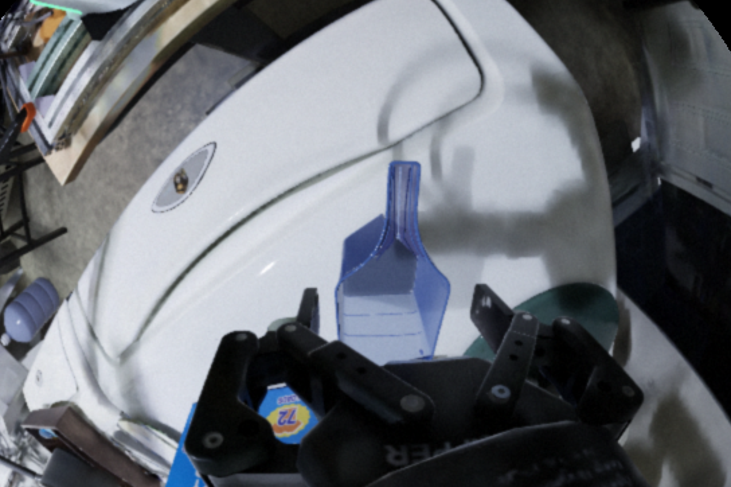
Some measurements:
To get the tool pointing straight at the washing machine at <328, 90>, which way do I go and by how much, in cm? Roughly is fine. Reply in plain English.
Answer: I'd say 4 centimeters to the left and 13 centimeters up.
left or right of the gripper, the spot at <274, 89>? Reply in plain English.
Answer: left
how far left-right is the spot at <281, 304> relative to the hand
In cm, please. Roughly is fine. Reply in plain English.
Answer: 8 centimeters to the left.
What does the arm have to do, in the gripper's frame, to bring its fingertips to the spot at <133, 53>, in cm? Roughly is fine. Reply in plain English.
Answer: Move the gripper 27 centimeters to the left, 23 centimeters up and 15 centimeters forward.
Determine if the end effector, advanced 5 centimeters along its pointing direction, would still be short of the washing machine at <328, 90>. Return a boolean.
Answer: true
Along the line the hand is pointing, how far ahead of the fingertips does the spot at <274, 89> lie, in cm? Roughly is fine. Reply in plain English.
Answer: 10 centimeters ahead.
